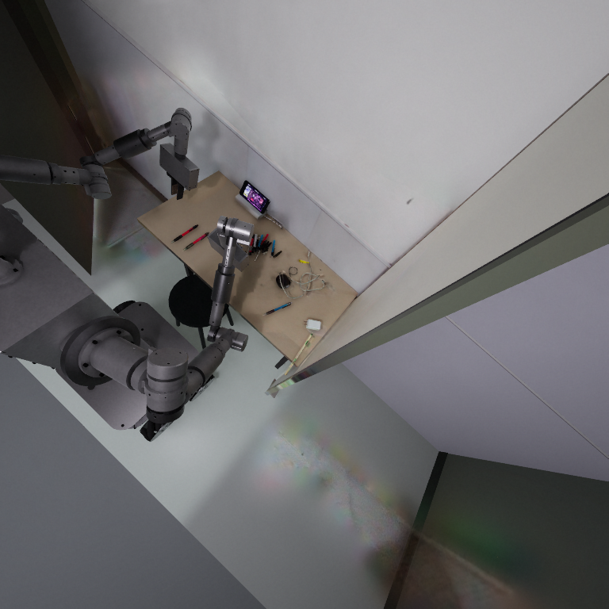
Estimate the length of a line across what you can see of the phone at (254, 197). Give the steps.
True size ≈ 15.6 cm
Opposite edges: (242, 186), (267, 208)
Apparent size = sqrt((267 - 242)^2 + (208 - 186)^2) = 33 px
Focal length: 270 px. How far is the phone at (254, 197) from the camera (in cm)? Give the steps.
Distance = focal length * true size / apparent size = 270 * 15.6 / 33 = 127.6 cm
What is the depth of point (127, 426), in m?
1.259
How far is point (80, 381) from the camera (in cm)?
59.7
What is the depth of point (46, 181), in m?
0.824
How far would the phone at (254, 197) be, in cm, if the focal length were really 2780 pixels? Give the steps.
Distance = focal length * true size / apparent size = 2780 * 15.6 / 33 = 1314.2 cm
